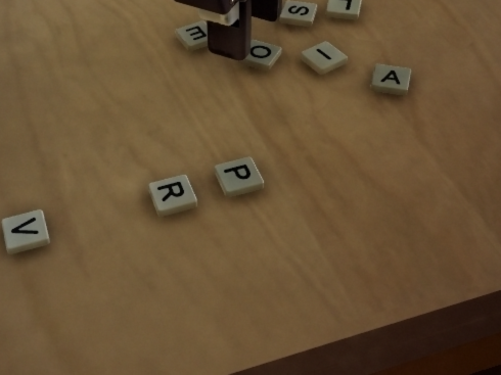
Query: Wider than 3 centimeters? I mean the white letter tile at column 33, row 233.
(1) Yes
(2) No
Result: 2
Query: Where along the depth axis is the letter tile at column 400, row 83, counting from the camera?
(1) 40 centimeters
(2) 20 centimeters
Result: 1
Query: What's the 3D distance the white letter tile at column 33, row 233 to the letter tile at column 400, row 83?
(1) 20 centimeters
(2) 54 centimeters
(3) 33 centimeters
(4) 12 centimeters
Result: 1
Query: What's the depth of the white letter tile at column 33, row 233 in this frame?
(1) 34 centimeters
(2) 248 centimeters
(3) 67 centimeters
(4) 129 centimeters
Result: 1
